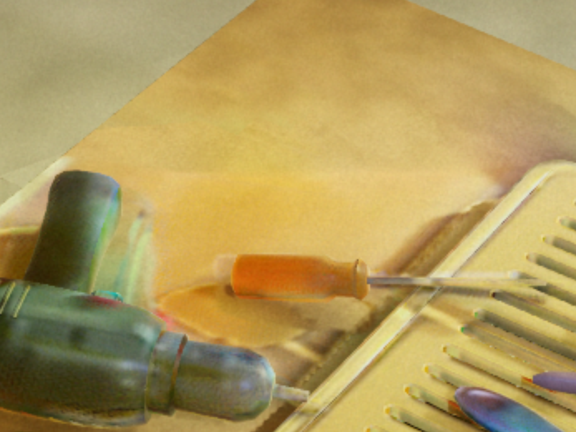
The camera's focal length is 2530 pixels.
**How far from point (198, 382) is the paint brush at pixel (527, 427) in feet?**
0.6

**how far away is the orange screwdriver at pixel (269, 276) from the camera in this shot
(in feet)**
4.7

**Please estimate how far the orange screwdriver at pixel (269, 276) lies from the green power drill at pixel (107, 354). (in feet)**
0.5

